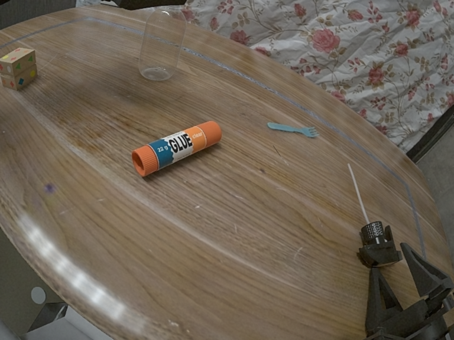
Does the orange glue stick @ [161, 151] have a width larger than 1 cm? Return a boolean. true
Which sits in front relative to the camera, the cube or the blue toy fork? the cube
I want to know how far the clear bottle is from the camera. 23.8 cm
